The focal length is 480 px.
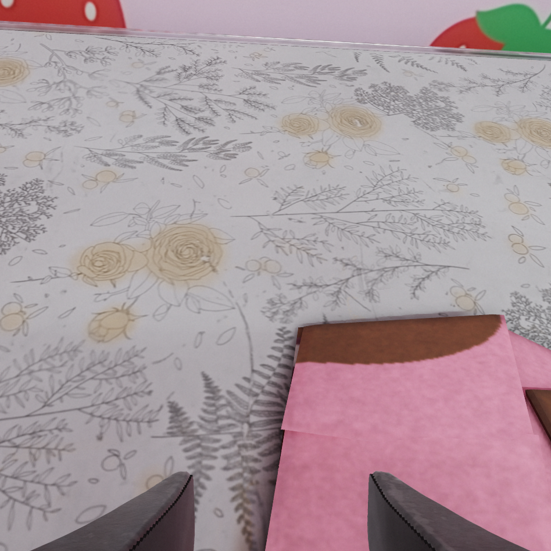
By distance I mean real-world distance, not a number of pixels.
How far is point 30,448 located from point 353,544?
0.13 metres

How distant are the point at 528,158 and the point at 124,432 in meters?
0.32

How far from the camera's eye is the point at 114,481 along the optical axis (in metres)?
0.19

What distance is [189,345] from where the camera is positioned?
225 mm

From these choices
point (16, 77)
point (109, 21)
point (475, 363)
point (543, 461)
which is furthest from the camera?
point (109, 21)

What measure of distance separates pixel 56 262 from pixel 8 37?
0.24m

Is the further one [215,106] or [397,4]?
[397,4]

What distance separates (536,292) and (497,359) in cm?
8.3

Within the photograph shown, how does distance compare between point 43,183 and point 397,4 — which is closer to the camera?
point 43,183

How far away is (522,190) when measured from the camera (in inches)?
12.53

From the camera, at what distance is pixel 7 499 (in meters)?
0.18

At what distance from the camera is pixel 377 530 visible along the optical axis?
83 mm

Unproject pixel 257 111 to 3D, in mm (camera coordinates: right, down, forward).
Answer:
(-13, -120, 346)

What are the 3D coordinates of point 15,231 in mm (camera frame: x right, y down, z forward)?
(-141, -24, 258)

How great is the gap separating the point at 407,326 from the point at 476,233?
4.02 inches

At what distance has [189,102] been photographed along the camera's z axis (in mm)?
345

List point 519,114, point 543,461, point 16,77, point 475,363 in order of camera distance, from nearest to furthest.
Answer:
point 543,461 < point 475,363 < point 16,77 < point 519,114

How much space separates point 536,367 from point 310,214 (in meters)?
0.14

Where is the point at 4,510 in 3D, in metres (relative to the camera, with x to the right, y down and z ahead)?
(-0.100, 0.087, 0.177)

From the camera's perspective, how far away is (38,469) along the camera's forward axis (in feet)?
0.61

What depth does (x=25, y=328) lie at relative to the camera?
0.22 meters

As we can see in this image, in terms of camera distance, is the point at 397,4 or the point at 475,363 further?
the point at 397,4

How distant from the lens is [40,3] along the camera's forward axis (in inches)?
16.37
